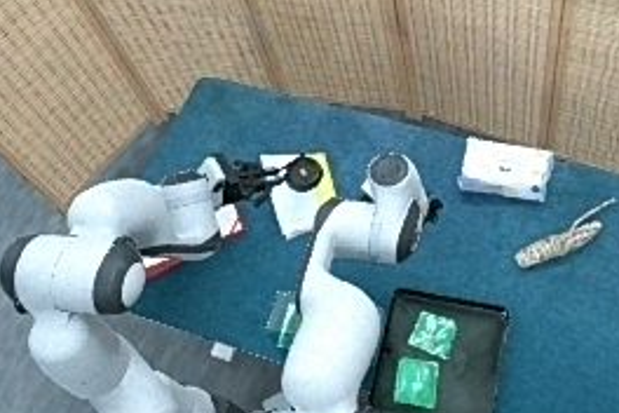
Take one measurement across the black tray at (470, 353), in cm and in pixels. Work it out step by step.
Actual span ≈ 27.4 cm
Edge pixels: (380, 347), (501, 371)
Apparent span = √((501 − 380)² + (371 − 347)²) = 123 px
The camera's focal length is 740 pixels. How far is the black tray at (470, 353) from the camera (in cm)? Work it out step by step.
Distance from the camera = focal length × actual span / apparent span = 740 × 27.4 / 123 = 164.8 cm
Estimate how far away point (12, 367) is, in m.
2.47
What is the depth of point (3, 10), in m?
2.13
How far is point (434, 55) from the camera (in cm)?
244.6
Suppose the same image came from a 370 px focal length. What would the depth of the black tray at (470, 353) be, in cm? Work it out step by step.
Distance from the camera = focal length × actual span / apparent span = 370 × 27.4 / 123 = 82.4 cm
